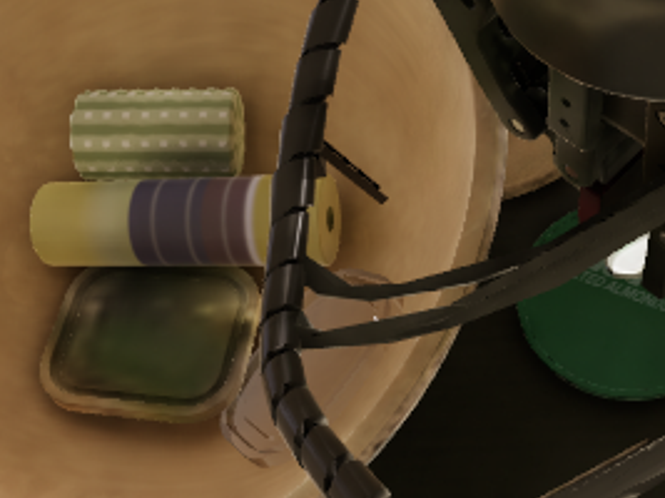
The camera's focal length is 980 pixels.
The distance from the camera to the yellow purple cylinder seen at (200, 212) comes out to 0.429 m.
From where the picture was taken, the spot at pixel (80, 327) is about 0.462 m away.
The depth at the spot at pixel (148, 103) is 0.447 m.
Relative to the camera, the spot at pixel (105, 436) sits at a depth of 0.440 m.
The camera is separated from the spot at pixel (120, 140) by 0.442 m.
